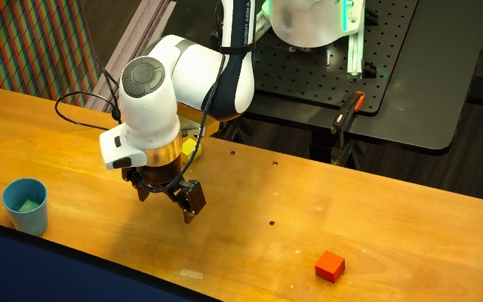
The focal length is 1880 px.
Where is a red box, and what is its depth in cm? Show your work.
Pixel: (331, 262)
Endpoints: (317, 260), (342, 273)
Size in the image = sqrt((342 - 317)**2 + (273 - 260)**2) = 28 px
Actual size ~ 4.9 cm
Depth = focal length * actual size / size in the image = 1880 * 4.9 / 28 = 329.0 cm
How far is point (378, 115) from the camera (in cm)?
337.5
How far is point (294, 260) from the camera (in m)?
3.180
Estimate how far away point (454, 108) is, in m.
3.374
